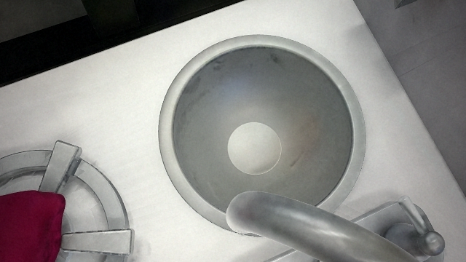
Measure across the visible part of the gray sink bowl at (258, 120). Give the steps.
True span ~ 16.4 cm
Edges: (160, 151), (361, 108)
Span in the image = sqrt((361 - 160)**2 + (151 - 108)**2) = 206 px
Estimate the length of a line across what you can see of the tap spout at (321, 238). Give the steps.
True span ~ 1.9 cm
Edges: (315, 258), (330, 212)
Span in the image = sqrt((330 - 315)**2 + (258 - 212)**2) = 48 px
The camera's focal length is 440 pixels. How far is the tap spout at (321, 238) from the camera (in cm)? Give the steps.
Depth = focal length * true span / span in the image = 440 * 1.9 / 48 = 17.4 cm
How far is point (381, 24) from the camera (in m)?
0.361
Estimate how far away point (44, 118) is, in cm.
34.0
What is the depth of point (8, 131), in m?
0.335
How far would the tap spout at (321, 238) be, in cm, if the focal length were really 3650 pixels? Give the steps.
Depth = focal length * true span / span in the image = 3650 * 1.9 / 48 = 144.5 cm
